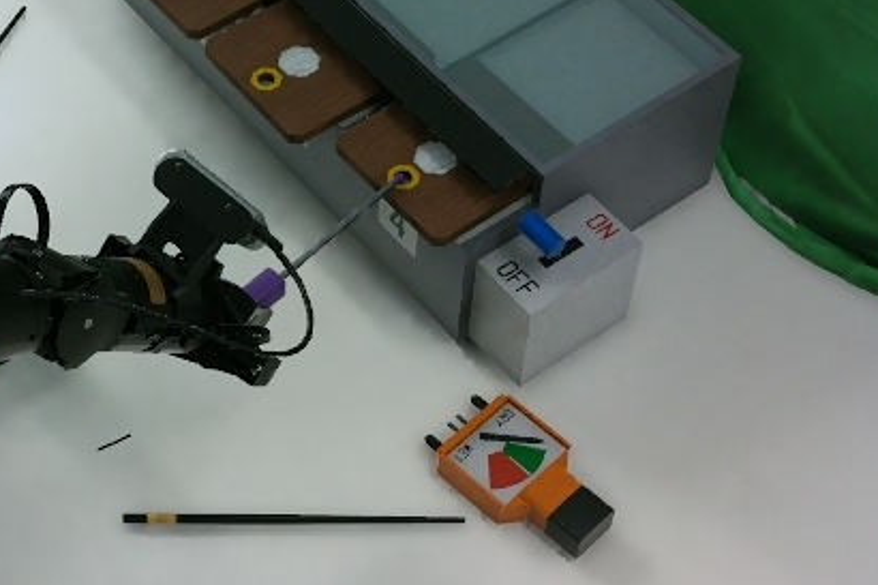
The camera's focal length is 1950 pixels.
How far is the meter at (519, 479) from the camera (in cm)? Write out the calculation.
Actual size: about 7.8 cm
Edges: (488, 517), (558, 433)
Apparent size = sqrt((558 - 488)^2 + (517 - 433)^2) = 109 px
Depth = focal length * actual size / apparent size = 1950 * 7.8 / 109 = 139.5 cm
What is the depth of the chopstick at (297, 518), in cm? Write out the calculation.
Actual size: about 23.6 cm
Edges: (122, 518), (464, 518)
Apparent size = 464 - 122 = 342 px
Depth = focal length * actual size / apparent size = 1950 * 23.6 / 342 = 134.6 cm
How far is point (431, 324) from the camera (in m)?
1.45
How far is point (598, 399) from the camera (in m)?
1.40
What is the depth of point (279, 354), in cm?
108.8
